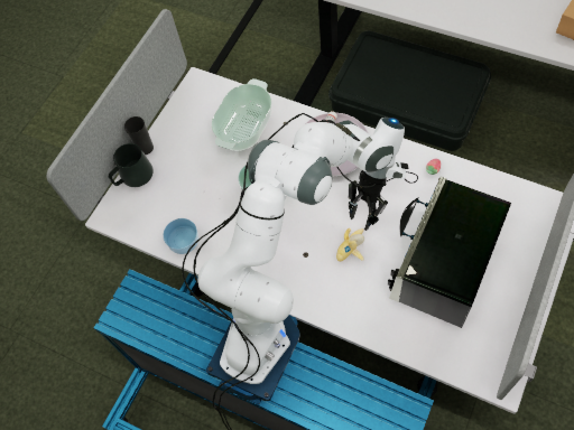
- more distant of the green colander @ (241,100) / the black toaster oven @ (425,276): the green colander
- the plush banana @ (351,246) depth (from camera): 2.16 m
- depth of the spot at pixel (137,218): 2.34 m
